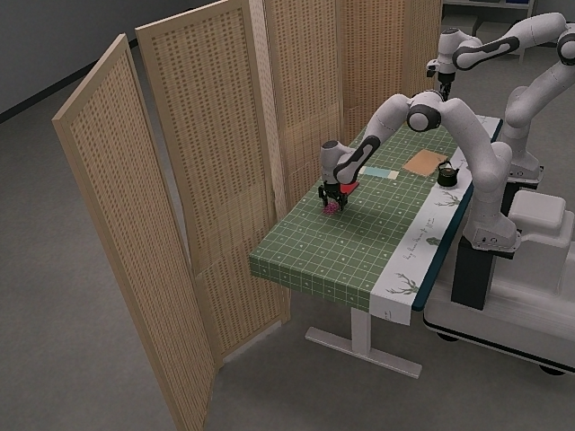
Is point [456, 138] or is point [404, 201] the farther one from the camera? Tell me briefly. That's point [404, 201].
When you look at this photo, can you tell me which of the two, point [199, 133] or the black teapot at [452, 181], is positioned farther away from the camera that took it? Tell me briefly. Farther: the black teapot at [452, 181]
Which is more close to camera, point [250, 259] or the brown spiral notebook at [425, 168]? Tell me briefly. The closer one is point [250, 259].
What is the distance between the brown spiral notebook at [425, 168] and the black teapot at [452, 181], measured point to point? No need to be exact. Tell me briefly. I'd say 0.2m.
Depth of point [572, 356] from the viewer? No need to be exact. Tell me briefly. The camera is 2.3m from point [572, 356].
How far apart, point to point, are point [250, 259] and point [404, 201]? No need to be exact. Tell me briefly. Roughly 0.8m in a straight line.
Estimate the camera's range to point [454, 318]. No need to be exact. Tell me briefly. Depth: 2.5m.
